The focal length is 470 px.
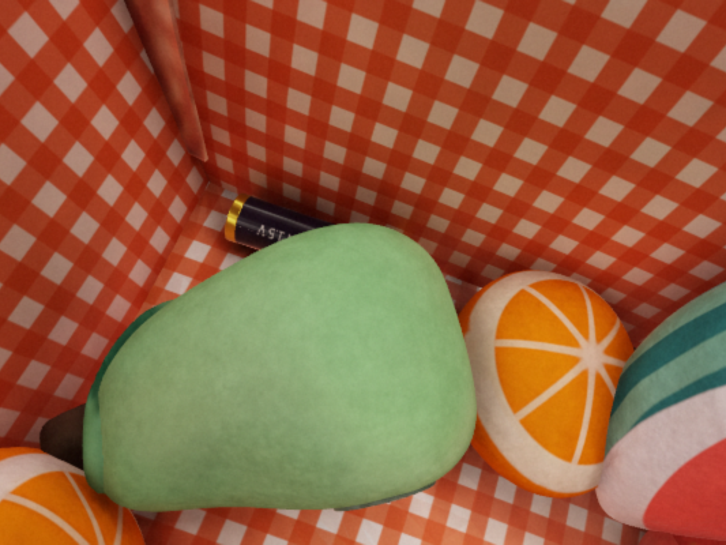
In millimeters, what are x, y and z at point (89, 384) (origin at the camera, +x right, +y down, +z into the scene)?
(-69, 29, 123)

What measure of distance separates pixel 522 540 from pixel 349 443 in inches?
3.09

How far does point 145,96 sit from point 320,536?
0.382ft

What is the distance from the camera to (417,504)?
12.2 centimetres

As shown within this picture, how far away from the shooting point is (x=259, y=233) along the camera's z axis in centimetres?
13.3

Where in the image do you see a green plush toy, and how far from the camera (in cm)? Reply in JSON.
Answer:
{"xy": [200, 382], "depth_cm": 8.0}

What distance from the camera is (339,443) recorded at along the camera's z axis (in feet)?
0.240

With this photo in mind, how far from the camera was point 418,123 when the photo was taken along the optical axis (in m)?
0.105

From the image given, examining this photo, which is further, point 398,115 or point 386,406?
point 398,115

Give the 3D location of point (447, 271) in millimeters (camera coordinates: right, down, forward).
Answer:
(26, 0, 144)

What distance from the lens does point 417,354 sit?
0.256 ft

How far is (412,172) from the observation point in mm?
116

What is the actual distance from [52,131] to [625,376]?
0.424ft

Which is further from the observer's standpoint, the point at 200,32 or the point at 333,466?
the point at 200,32

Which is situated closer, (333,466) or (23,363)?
(333,466)

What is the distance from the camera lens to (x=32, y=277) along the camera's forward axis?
10.0 centimetres

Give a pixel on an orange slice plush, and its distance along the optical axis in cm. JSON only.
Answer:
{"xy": [535, 365], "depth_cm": 10.0}

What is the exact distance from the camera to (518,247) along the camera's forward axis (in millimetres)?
125
